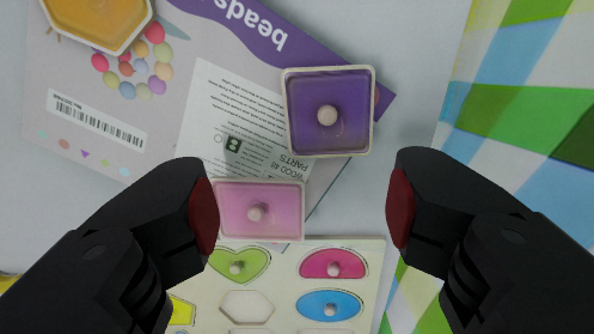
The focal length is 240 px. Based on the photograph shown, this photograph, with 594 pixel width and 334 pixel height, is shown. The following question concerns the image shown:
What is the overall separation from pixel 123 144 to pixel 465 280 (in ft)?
0.704

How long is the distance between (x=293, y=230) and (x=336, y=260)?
0.283 ft

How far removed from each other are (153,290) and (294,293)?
0.226 m

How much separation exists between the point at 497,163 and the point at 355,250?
0.518 feet

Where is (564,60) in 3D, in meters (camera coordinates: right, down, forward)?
(0.211, -0.084, 0.185)

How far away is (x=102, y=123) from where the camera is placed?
0.555 feet

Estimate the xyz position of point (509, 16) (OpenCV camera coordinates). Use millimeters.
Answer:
(209, -148, 232)

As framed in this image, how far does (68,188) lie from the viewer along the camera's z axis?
0.235 m

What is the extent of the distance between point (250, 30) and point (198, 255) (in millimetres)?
128

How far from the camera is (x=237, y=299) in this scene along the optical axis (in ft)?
0.961

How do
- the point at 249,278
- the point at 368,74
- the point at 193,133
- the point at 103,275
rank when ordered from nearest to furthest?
the point at 103,275, the point at 368,74, the point at 193,133, the point at 249,278

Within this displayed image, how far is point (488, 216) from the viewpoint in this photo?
79 millimetres

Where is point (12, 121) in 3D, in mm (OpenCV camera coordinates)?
(-246, -39, 207)

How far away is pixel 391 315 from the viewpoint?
309mm

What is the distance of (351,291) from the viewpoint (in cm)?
27.6

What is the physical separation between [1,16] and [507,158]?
41.8 centimetres

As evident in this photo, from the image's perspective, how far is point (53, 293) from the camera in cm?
6.3

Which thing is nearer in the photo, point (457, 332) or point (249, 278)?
point (457, 332)

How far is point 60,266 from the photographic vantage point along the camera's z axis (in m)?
0.071

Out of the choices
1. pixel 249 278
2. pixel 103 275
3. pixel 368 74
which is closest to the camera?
pixel 103 275

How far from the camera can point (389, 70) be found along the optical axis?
0.185 meters

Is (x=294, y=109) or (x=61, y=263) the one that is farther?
(x=294, y=109)
